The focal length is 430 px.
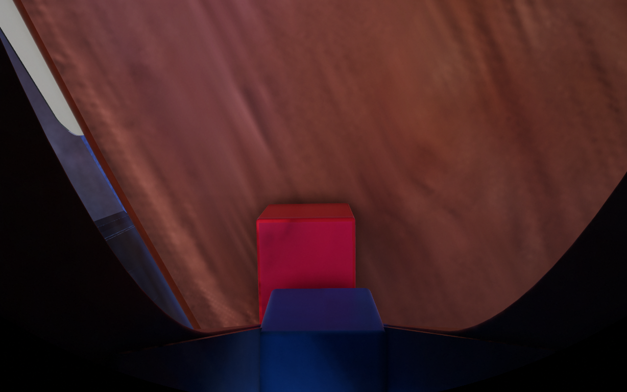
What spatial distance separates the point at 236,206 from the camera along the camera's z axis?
0.16 m

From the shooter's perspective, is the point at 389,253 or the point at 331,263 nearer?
the point at 331,263

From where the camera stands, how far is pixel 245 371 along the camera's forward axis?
0.08 m

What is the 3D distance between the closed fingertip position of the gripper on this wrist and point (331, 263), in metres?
0.02

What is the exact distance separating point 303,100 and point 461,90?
5.7 cm

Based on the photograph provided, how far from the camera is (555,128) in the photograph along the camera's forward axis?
15.8 cm

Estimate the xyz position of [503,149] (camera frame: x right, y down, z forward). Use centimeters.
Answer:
(7.0, -1.7, 16.0)

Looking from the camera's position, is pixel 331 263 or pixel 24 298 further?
pixel 331 263

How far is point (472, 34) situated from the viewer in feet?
0.51

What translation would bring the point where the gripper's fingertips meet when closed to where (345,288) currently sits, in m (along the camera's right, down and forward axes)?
(0.008, -0.013, 0.004)

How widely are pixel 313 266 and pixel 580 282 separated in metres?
0.10

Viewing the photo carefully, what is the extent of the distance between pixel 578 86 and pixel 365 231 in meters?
0.09

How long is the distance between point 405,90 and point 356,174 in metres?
0.04

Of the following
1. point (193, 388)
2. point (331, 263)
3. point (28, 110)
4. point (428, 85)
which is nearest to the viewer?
point (28, 110)

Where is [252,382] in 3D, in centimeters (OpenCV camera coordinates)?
(-1.3, 3.9, 9.0)

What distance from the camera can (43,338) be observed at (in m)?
0.03

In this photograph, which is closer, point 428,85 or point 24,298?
point 24,298

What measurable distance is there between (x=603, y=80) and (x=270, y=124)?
0.12 metres

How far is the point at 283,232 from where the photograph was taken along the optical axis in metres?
0.13

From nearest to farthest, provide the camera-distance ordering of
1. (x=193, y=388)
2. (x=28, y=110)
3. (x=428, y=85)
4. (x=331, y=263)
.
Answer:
1. (x=28, y=110)
2. (x=193, y=388)
3. (x=331, y=263)
4. (x=428, y=85)

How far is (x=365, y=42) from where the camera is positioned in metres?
0.16

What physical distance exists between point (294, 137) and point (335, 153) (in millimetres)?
16

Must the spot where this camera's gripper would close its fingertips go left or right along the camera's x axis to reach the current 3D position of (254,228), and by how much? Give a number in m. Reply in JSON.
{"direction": "left", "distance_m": 0.024}

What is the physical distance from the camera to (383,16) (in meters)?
0.15

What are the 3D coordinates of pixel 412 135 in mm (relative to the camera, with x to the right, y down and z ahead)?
(36, -22, 160)

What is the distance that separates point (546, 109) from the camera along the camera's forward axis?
0.517ft

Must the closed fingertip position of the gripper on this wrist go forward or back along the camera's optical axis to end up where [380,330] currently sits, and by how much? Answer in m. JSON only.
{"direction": "back", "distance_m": 0.024}
